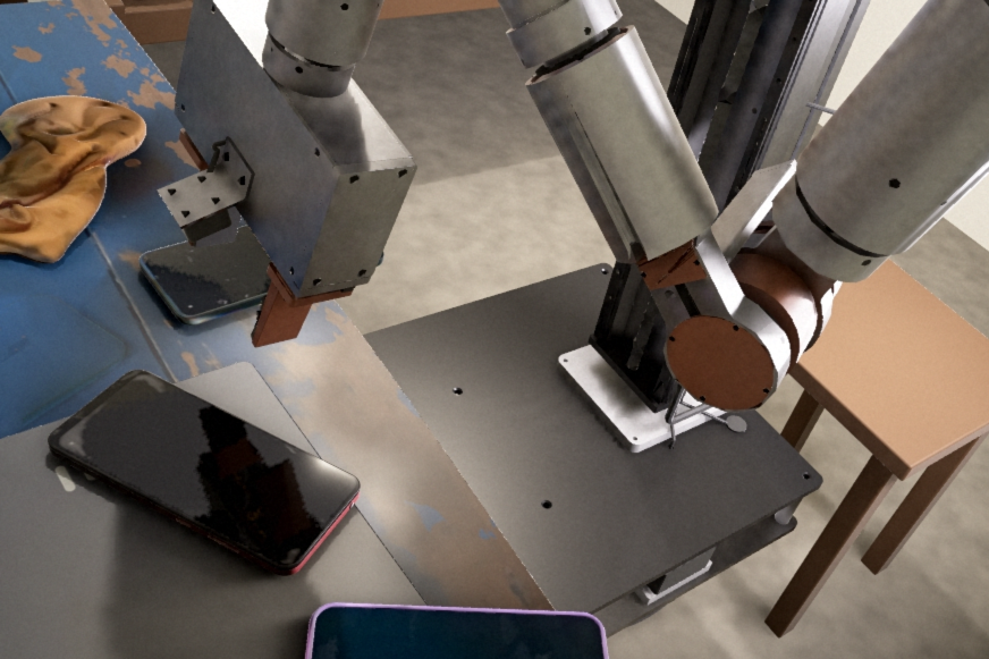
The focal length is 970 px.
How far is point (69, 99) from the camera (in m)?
0.788
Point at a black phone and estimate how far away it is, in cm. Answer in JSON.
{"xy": [200, 484], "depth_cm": 54.7}
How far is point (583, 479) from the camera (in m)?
1.140
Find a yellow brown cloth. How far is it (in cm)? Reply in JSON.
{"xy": [77, 148], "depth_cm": 74.4}
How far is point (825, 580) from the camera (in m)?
1.410
